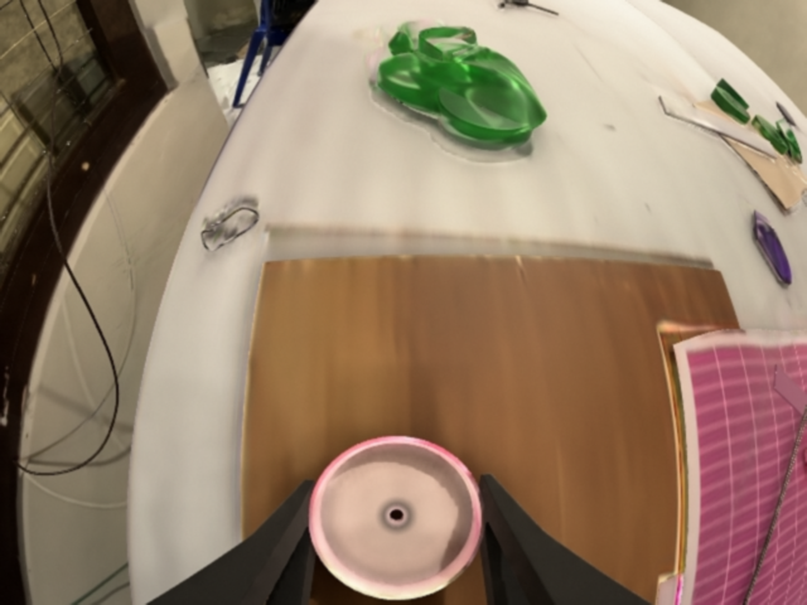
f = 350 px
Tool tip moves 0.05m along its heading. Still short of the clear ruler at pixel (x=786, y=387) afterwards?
Nope
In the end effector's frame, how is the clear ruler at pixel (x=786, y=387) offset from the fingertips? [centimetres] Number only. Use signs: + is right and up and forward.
(26.9, -1.2, 3.1)
